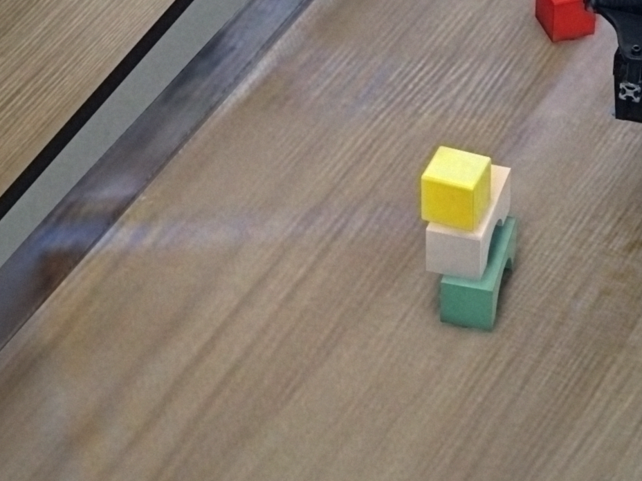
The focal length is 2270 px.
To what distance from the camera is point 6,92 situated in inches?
46.27

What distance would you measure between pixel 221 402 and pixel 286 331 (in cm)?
6.2

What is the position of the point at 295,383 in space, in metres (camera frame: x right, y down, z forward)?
(-0.013, 0.076, 1.202)

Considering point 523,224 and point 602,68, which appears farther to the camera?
point 602,68

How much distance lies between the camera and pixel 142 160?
4.377ft

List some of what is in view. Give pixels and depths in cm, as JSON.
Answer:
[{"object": "yellow cube", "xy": [460, 173], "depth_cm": 118.6}, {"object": "green arch block", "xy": [469, 309], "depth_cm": 122.0}, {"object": "beige arch block", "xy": [444, 240], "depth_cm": 120.0}]

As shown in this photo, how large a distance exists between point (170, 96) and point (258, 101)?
2.10 inches

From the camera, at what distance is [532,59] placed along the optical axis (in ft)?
4.608

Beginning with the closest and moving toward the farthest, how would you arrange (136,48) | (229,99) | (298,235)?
(136,48)
(298,235)
(229,99)

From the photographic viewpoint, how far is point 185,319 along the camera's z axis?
124.0 centimetres

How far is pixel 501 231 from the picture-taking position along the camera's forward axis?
1241 millimetres

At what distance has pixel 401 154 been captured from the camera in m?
1.339

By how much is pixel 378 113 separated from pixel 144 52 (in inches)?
7.99

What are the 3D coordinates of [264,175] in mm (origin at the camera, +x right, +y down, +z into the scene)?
(-33, -38, 1328)

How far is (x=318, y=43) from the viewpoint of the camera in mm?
1422

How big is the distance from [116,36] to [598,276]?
0.296 m

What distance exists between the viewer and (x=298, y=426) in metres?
1.178
